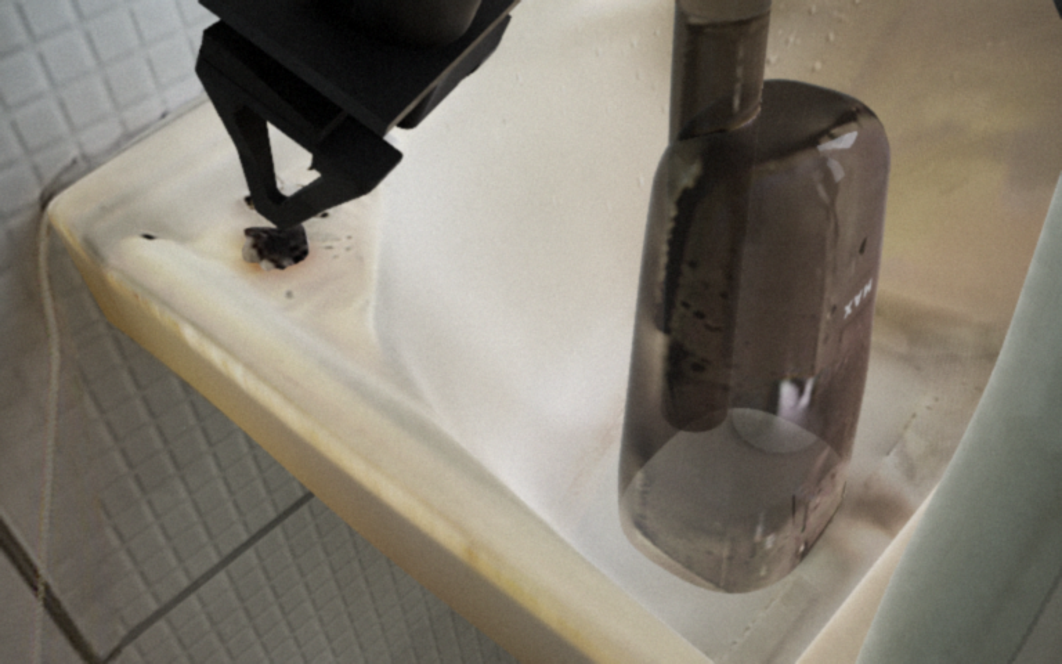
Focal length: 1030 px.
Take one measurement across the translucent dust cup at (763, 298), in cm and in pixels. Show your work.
Real size ≈ 10.2 cm
Edge pixels: (638, 284), (875, 311)
Size in the image = √((875 − 638)² + (311 − 284)²) = 239 px
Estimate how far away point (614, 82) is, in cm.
61.6
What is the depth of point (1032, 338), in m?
0.124
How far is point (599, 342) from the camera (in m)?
0.633
